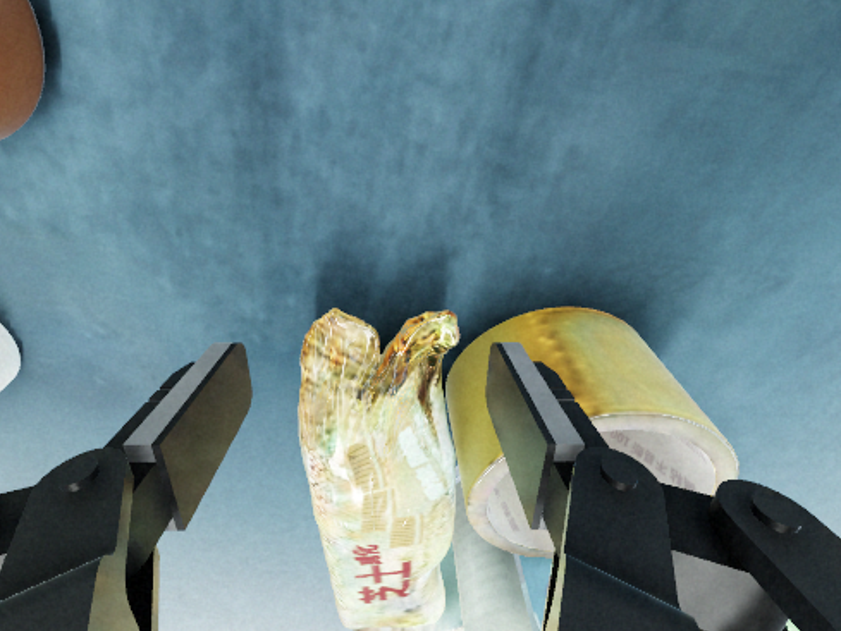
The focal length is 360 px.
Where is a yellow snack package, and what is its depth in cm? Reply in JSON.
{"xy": [370, 465], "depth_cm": 12.1}
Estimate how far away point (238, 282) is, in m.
0.145
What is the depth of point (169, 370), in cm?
16.9
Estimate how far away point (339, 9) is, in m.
0.100
